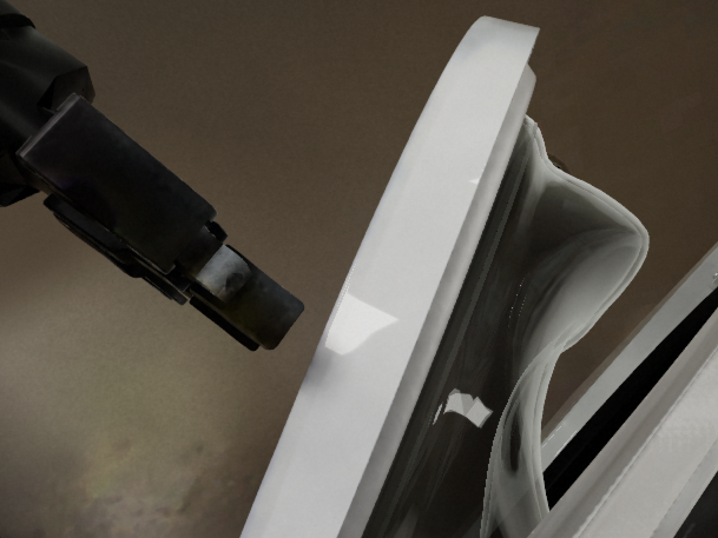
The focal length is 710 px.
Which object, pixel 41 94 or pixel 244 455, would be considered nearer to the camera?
pixel 41 94

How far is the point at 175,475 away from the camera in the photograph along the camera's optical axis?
1034 mm

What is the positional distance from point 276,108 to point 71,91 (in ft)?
3.785

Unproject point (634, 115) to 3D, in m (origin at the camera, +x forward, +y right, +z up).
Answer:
(1.458, 0.561, 0.312)

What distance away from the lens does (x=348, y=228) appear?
1.269m

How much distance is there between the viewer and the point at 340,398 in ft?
0.980

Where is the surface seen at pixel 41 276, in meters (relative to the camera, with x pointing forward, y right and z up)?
(1.178, -0.525, -0.012)

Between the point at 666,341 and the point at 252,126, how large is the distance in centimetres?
93.5

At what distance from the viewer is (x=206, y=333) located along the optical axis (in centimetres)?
114.9

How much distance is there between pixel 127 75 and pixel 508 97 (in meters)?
1.212

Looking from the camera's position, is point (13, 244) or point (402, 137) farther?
point (402, 137)

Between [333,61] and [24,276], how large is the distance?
72.8cm

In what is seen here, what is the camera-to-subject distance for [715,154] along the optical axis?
1.421 metres

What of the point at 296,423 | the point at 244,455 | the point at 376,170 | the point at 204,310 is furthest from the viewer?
the point at 376,170

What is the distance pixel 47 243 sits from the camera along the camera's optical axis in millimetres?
1210

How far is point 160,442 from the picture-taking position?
1.056 meters

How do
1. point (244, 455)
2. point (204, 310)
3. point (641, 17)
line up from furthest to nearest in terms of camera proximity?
point (641, 17), point (244, 455), point (204, 310)

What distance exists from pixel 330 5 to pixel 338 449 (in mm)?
1420

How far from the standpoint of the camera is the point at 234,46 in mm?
1474

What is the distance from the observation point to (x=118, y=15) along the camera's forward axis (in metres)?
1.494

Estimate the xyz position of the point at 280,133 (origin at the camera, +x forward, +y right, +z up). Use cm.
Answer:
(136.7, -15.1, 25.9)

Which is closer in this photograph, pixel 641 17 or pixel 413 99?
pixel 413 99

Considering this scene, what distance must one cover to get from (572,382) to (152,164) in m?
1.035
